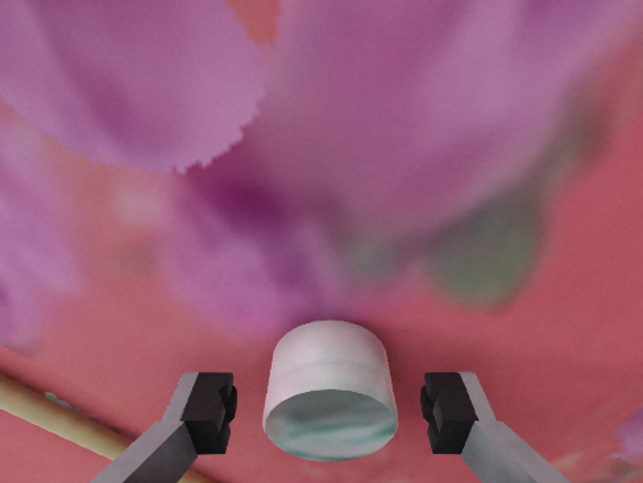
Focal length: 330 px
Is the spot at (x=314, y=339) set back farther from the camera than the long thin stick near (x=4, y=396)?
no
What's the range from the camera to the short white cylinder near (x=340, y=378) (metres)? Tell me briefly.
Estimated at 0.089 m.
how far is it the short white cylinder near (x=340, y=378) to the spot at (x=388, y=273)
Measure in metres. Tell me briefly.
The distance is about 0.033 m.
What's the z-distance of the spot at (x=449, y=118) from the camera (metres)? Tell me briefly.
Somewhere near 0.076 m.
